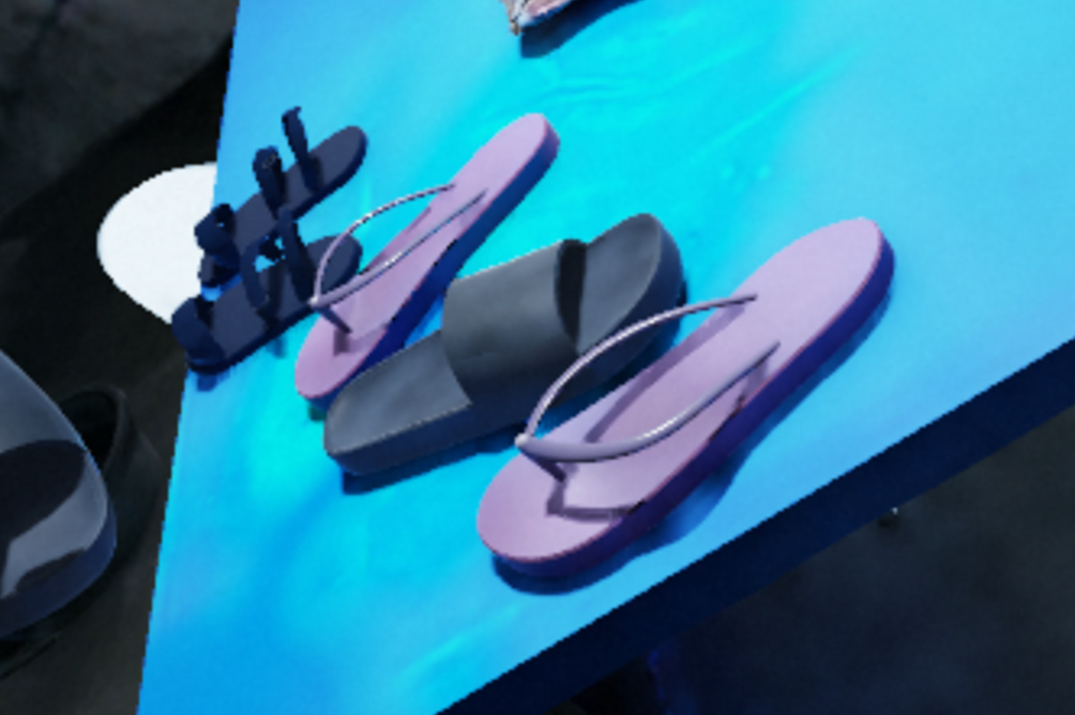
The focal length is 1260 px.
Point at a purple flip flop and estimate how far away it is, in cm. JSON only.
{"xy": [807, 286], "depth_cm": 63.0}
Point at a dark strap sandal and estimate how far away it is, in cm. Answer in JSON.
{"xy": [351, 140], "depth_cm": 108.1}
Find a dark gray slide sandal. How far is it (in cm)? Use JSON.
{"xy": [377, 415], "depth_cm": 78.0}
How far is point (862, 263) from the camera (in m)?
0.62
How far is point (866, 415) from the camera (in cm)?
58.4
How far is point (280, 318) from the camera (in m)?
0.95
